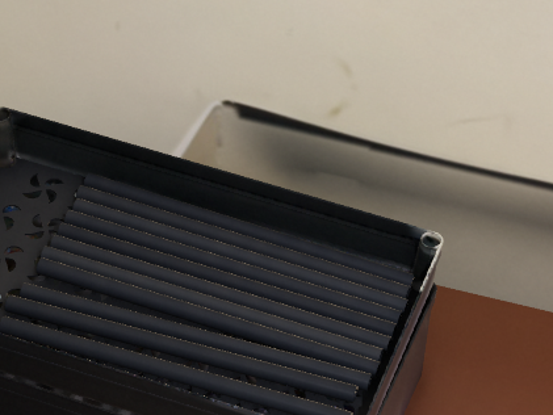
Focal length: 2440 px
> How far is the dark rod at pixel (206, 315) from me, looking through this camera?
A) 1.12 m
B) 1.71 m
B
> What depth would a depth sensor at the camera report for the surface at (125, 313)?
A) 0.39 m
B) 1.71 m
C) 3.57 m
D) 0.82 m
B
> How far does the dark rod at pixel (206, 315) sit from the surface at (326, 347)?
A) 0.26 m
B) 0.09 m
C) 0.45 m
D) 0.15 m
B
> Please report the distance between the lens and the surface at (120, 202).
A) 1.06 m
B) 0.63 m
C) 1.78 m
C
> Checking: how far is the surface at (326, 347) from my camera right now?
A) 1.70 m
B) 3.37 m
A
